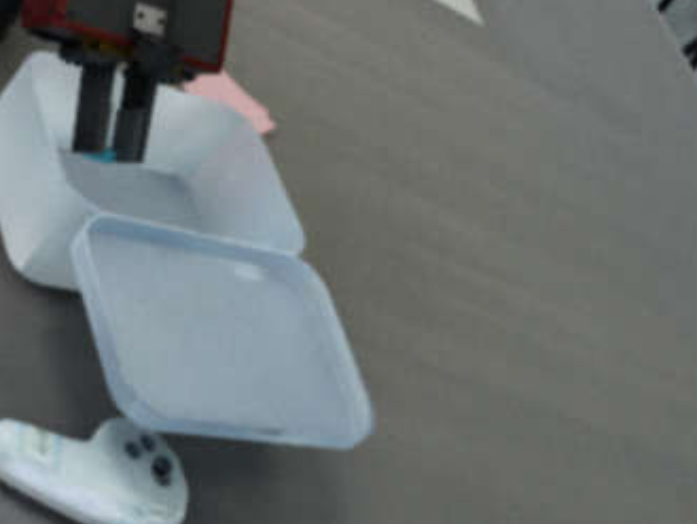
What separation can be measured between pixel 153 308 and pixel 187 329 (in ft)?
0.09

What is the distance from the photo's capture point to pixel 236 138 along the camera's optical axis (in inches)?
45.49

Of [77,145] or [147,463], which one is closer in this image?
[147,463]

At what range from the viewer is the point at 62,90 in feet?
3.46

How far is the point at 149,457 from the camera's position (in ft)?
2.96

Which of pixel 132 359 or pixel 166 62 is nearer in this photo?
pixel 132 359

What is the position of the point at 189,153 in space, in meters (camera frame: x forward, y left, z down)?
(1.168, 0.128, -0.087)

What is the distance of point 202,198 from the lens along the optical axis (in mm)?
1173

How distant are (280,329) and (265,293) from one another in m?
0.03

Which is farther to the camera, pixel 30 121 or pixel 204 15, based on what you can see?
pixel 204 15

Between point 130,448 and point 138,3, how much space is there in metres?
0.31

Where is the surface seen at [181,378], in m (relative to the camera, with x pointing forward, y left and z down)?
(0.926, 0.106, 0.074)

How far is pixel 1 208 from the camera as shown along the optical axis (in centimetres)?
99.1

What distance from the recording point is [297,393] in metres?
1.00

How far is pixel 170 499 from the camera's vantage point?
2.917 ft

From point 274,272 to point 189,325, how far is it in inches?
4.77

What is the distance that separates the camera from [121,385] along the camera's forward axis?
86.5 centimetres

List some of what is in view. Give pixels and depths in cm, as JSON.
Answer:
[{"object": "plastic box", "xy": [166, 293], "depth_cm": 96.6}, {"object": "white game controller", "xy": [128, 474], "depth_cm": 88.0}]
